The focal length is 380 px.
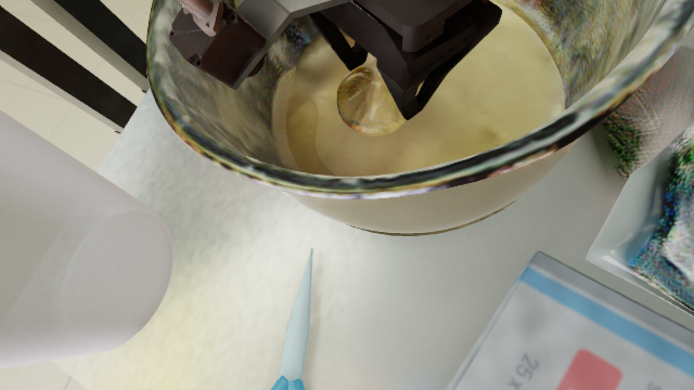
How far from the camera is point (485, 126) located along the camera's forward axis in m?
0.24

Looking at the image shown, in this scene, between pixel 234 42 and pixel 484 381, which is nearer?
pixel 234 42

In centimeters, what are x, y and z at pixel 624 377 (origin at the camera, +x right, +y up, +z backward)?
(11.3, -7.4, -15.4)

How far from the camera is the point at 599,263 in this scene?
0.570 ft

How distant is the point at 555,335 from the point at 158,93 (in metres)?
0.21

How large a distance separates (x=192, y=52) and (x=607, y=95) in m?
0.14

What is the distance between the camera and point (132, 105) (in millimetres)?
647

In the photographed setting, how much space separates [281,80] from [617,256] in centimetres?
24.1

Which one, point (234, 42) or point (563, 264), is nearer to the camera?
point (234, 42)

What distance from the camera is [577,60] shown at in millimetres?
221

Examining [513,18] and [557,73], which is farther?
[513,18]

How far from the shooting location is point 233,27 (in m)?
0.14

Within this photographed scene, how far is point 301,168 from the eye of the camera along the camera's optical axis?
0.870 ft

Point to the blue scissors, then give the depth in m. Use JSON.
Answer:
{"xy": [297, 327], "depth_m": 0.227}

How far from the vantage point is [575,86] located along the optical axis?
22.2 centimetres

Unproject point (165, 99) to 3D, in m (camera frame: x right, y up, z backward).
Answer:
(-0.081, 0.043, -0.168)

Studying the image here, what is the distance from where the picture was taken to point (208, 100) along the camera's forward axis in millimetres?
204

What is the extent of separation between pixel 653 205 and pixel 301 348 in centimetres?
19.1
